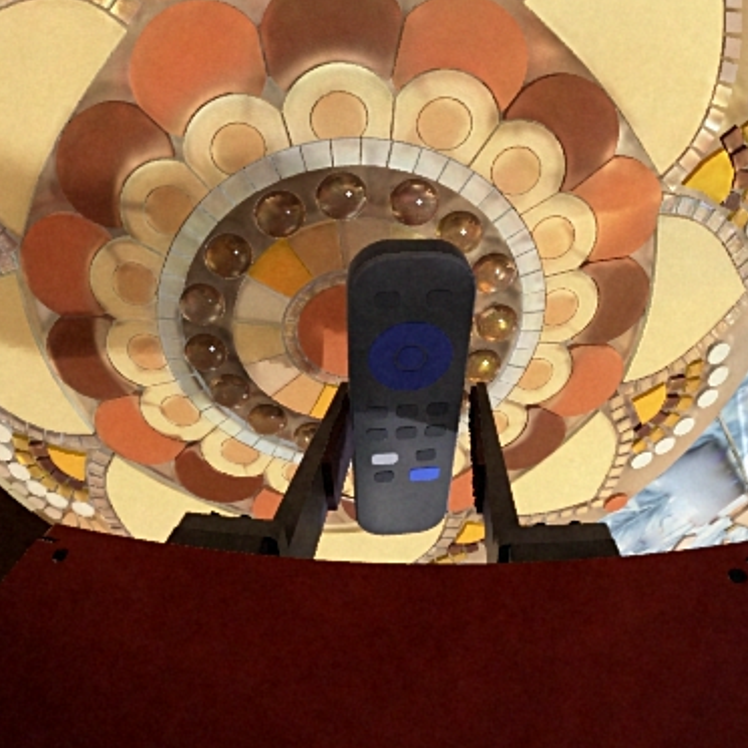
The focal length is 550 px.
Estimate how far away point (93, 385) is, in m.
0.217
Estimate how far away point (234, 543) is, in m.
0.106
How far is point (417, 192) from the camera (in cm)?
19.7
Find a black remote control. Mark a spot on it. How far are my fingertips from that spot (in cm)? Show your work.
Where the fingertips would meet: pixel (413, 406), depth ≈ 20.9 cm
Black remote control: pixel (413, 403), depth ≈ 19.1 cm
Ahead = object depth − fingertip depth = 19.1 − 20.9 = -1.8 cm
Right of the fingertips ≈ 0.1 cm
Down from the fingertips ≈ -0.4 cm
Total distance = √(ahead² + right² + down²) = √((-1.8)² + 0.1² + (-0.4)²) = 1.8 cm
